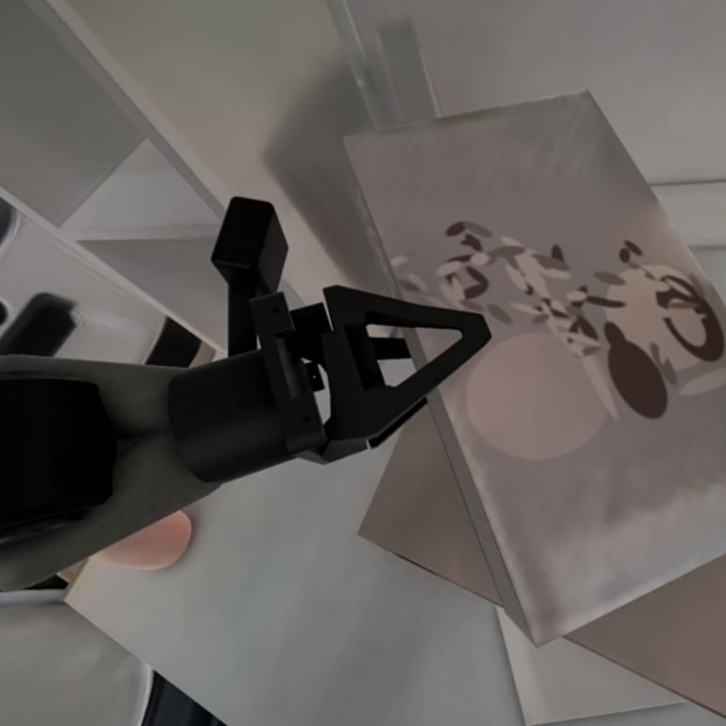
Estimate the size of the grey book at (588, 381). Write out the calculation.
True size ≈ 26.5 cm
Opposite edges: (453, 114), (685, 573)
Size in pixels = √((685 − 453)² + (573 − 114)²) = 514 px
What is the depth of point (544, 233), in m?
0.21
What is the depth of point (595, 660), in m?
0.28
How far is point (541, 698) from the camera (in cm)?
27.4
